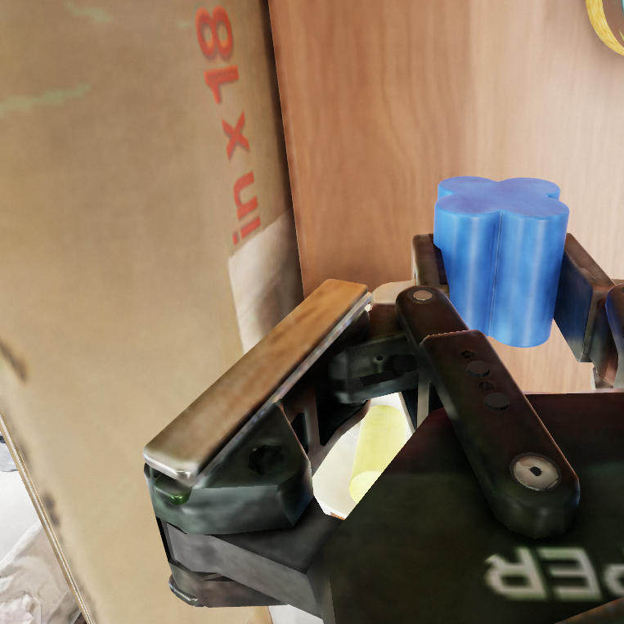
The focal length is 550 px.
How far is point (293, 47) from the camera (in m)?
0.269
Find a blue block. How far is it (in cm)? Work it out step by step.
Position in the image: (496, 264)
Opposite edges: (440, 249), (561, 268)
Size in pixels = √((561 − 440)² + (268 − 249)²) = 122 px
True size ≈ 3.3 cm
Distance = focal length × true size ÷ size in pixels = 550 × 3.3 ÷ 122 = 14.9 cm
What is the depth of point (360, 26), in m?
0.261
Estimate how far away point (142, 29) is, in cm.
21.9
